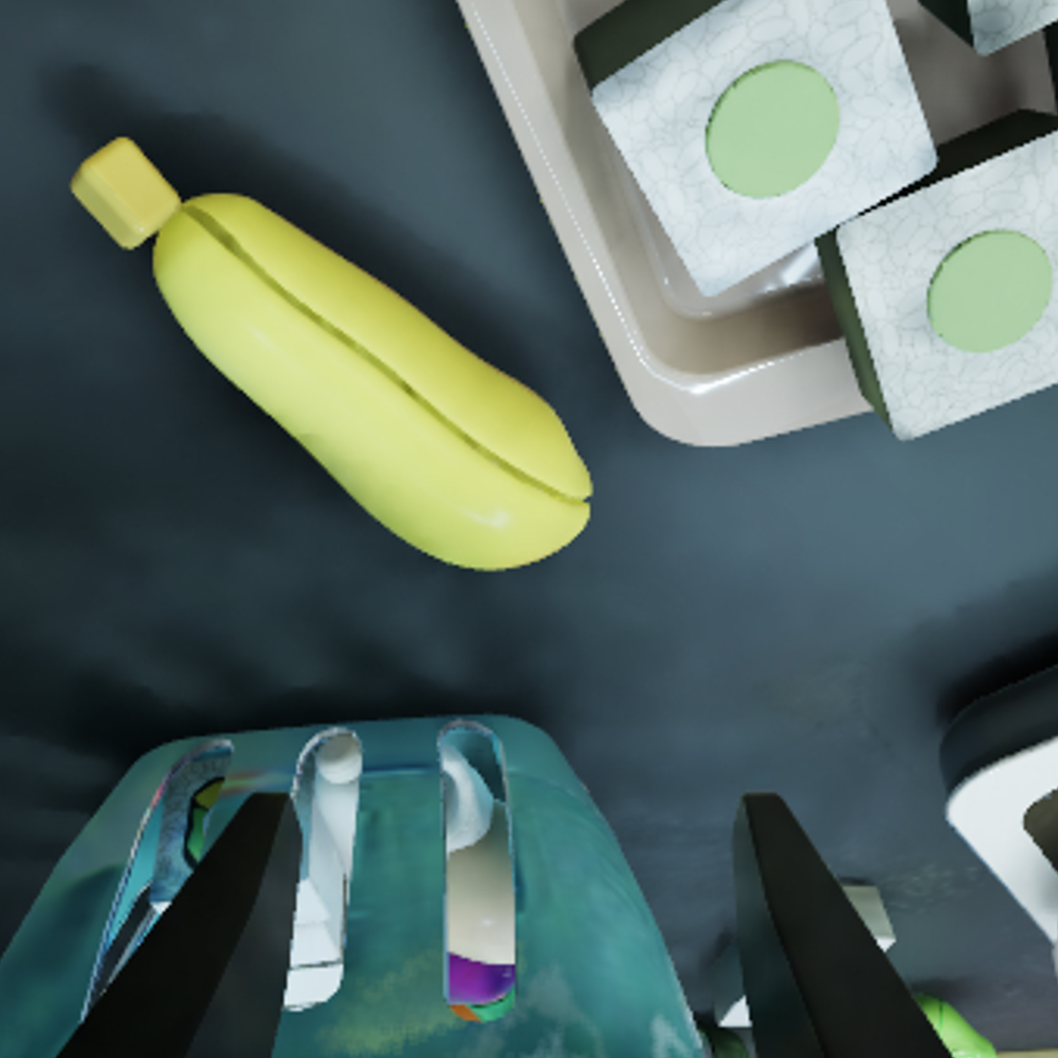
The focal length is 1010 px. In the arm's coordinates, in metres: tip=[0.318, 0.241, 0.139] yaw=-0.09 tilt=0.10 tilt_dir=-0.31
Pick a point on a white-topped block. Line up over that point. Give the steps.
White-topped block: at (750, 60)
Going straight down, the gripper lands at: (482, 431)
Offset right in the image ≈ 0.037 m
Offset up in the image ≈ 0.054 m
Image right, in the arm's axes = (cos(yaw), sin(yaw)) = (cos(-0.09), sin(-0.09)) = (0.996, -0.090)
Image up, in the arm's axes = (-sin(yaw), cos(yaw)) = (0.090, 0.996)
Move = offset right · image right + offset up · image up = 0.037 · (0.996, -0.090) + 0.054 · (0.090, 0.996) = (0.042, 0.050) m
Goal = tip + move = (0.318, 0.241) + (0.042, 0.050) = (0.360, 0.291) m
Distance to move = √(0.042² + 0.050²) = 0.065 m
Already lined up (within 0.02 m)? 0.065 ≥ 0.02, so no
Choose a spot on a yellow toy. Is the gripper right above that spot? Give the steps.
Yellow toy: at (360, 410)
Going straight down, the gripper lands at: (482, 431)
Offset right in the image ≈ -0.019 m
Offset up in the image ≈ 0.006 m
Image right, in the arm's axes = (cos(yaw), sin(yaw)) = (cos(-0.09), sin(-0.09)) = (0.996, -0.090)
Image up, in the arm's axes = (-sin(yaw), cos(yaw)) = (0.090, 0.996)
Move = offset right · image right + offset up · image up = -0.019 · (0.996, -0.090) + 0.006 · (0.090, 0.996) = (-0.018, 0.008) m
Goal = tip + move = (0.318, 0.241) + (-0.018, 0.008) = (0.300, 0.249) m
Distance to move = √((-0.018)² + 0.008²) = 0.01970 m
Lined up (within 0.02 m)? 0.01970 < 0.02, so yes
